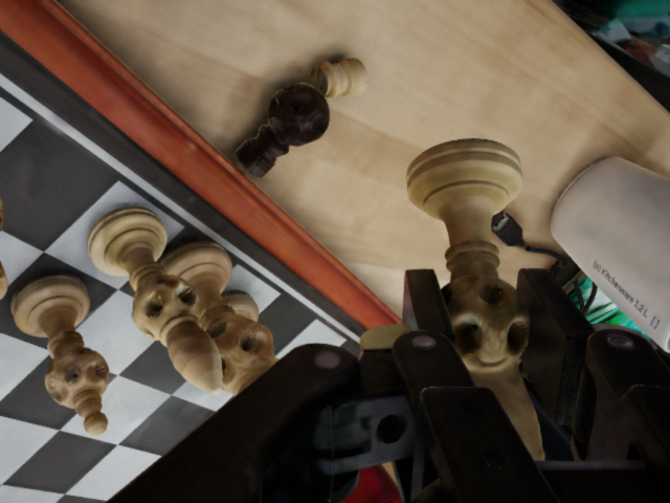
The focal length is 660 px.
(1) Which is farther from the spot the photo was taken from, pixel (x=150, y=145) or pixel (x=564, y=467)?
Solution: Pixel (x=150, y=145)
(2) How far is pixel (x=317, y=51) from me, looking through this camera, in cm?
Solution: Roughly 28.3 cm
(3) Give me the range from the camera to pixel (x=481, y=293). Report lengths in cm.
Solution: Roughly 15.5 cm
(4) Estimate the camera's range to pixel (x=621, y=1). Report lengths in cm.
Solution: Roughly 168.6 cm
